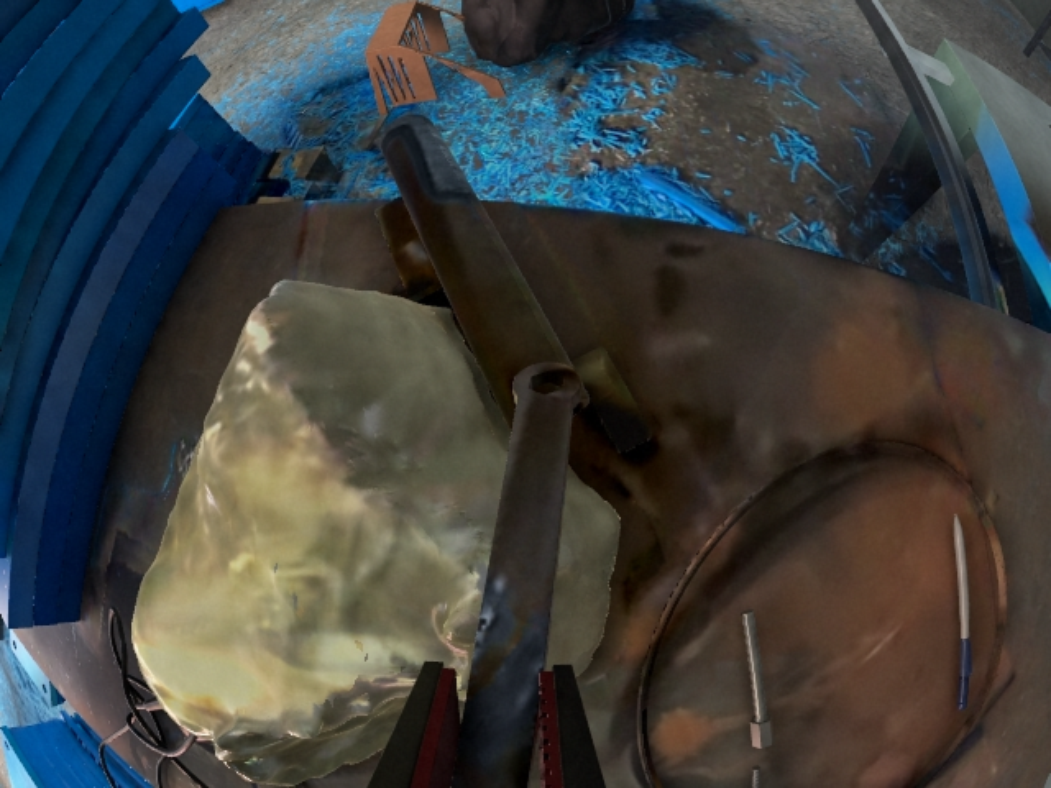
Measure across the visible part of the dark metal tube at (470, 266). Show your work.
True span ~ 4.5 cm
Edge pixels: (440, 281), (507, 248)
Span in the image = sqrt((507 - 440)**2 + (281 - 248)**2) = 75 px
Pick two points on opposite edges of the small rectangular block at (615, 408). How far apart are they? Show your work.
True span ~ 6.2 cm
Edge pixels: (586, 353), (636, 446)
Span in the image = sqrt((636 - 586)**2 + (446 - 353)**2) = 106 px
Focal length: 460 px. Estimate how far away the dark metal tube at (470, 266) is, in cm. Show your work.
Distance = focal length * true span / span in the image = 460 * 4.5 / 75 = 27.6 cm
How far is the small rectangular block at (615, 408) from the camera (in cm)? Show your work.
Distance = focal length * true span / span in the image = 460 * 6.2 / 106 = 26.9 cm
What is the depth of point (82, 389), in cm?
27.2
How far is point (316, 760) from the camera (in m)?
0.160
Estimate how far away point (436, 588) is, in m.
0.169
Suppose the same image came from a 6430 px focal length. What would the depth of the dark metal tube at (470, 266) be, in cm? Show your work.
Distance = focal length * true span / span in the image = 6430 * 4.5 / 75 = 385.8 cm
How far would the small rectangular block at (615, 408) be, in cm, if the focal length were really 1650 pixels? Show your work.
Distance = focal length * true span / span in the image = 1650 * 6.2 / 106 = 96.5 cm
